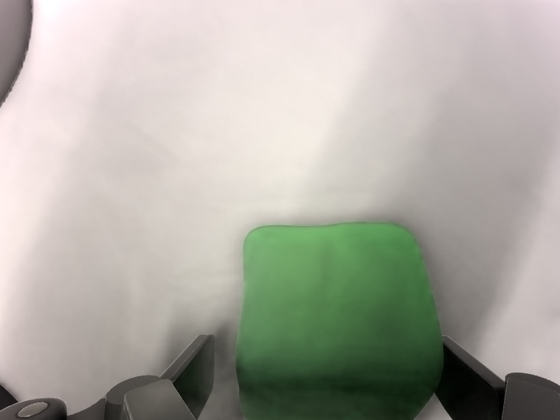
Work out how far the spot at column 490, row 134 is from the green rounded square block seen at column 348, row 324. Looks like 12.1 cm.
Work out how far the spot at column 515, row 274 is from the spot at column 398, row 265. Looks like 7.4 cm.
Work out how far the spot at column 381, row 371 is from the spot at column 86, row 40. Looks like 20.6 cm.
Work out how far the spot at column 10, row 368 is from the spot at column 178, row 23. Looks like 19.9 cm.
From the camera, how far is the spot at column 178, row 23? Approximately 15.4 cm.
Tell me the distance from the camera to the spot at column 381, row 371. Close to 9.1 cm.
Depth to the green rounded square block seen at column 348, row 324, please. Estimated at 9.9 cm.
